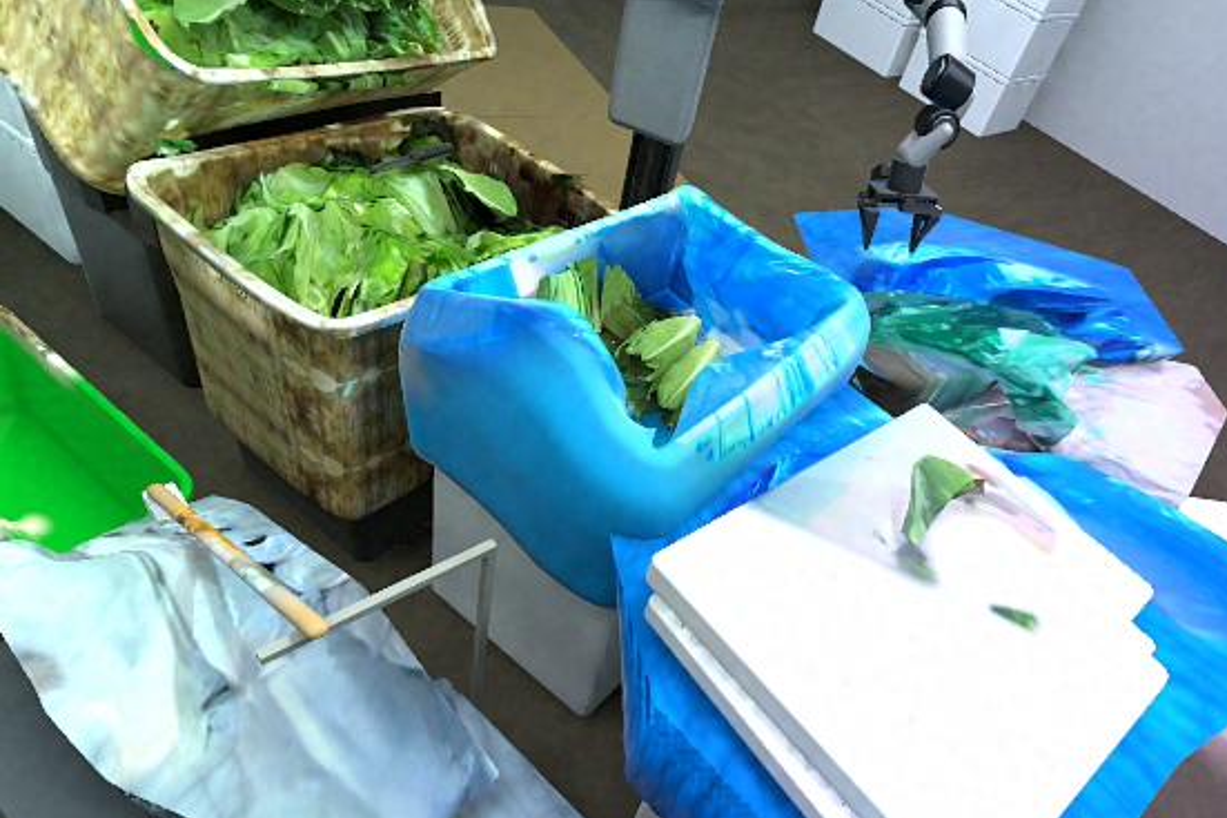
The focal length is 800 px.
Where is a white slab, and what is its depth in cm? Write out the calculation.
Location: (889, 667)
Opposite edges: (797, 474), (1035, 736)
Span in the image = sqrt((1035 - 797)^2 + (736 - 474)^2) = 354 px
Actual span ≈ 41.7 cm
Depth = focal length * actual span / span in the image = 800 * 41.7 / 354 = 94.2 cm
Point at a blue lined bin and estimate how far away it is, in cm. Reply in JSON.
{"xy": [477, 406], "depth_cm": 106.2}
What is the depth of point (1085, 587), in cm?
105.9
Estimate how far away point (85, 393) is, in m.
1.391
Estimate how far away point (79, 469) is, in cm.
155.1
